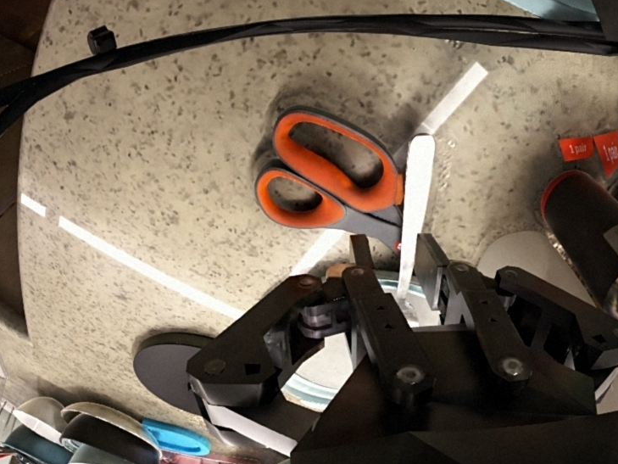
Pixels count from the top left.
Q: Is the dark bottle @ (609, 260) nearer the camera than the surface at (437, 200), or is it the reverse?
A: the dark bottle @ (609, 260)
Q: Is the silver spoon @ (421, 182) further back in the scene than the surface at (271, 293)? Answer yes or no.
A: yes
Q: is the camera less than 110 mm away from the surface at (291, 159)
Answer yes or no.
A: no
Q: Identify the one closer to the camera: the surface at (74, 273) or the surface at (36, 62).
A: the surface at (36, 62)
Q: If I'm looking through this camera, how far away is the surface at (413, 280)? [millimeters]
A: 221 mm
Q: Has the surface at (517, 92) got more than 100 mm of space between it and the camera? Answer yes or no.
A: yes
